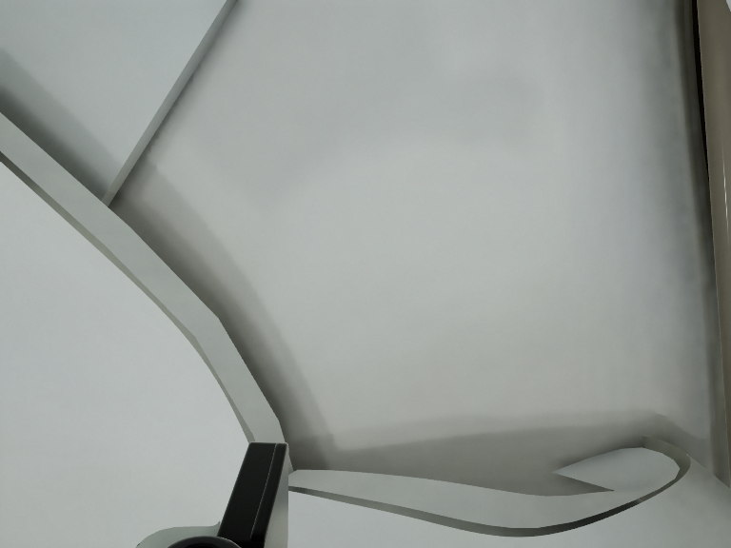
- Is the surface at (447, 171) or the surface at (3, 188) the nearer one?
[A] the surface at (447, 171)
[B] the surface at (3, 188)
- A
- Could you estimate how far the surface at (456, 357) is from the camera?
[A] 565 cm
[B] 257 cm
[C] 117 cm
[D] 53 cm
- D
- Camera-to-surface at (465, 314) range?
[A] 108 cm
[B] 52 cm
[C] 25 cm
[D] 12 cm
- B
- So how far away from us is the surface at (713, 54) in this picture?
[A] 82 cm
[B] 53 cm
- B
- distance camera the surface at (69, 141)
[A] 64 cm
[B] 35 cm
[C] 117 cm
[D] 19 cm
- A
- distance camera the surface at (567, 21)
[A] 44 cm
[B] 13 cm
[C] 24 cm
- A
